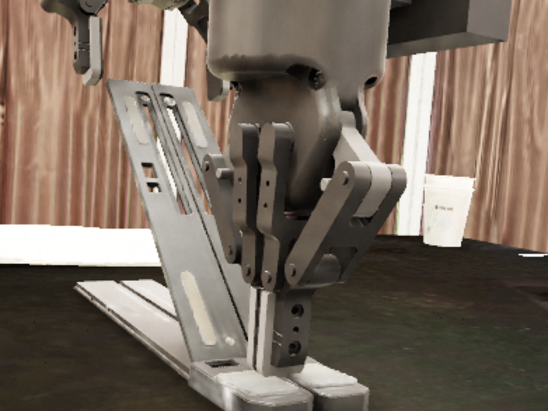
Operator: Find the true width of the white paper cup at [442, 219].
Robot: 6.0 cm
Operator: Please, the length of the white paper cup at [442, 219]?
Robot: 8.6 cm
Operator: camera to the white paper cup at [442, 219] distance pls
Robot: 97.8 cm
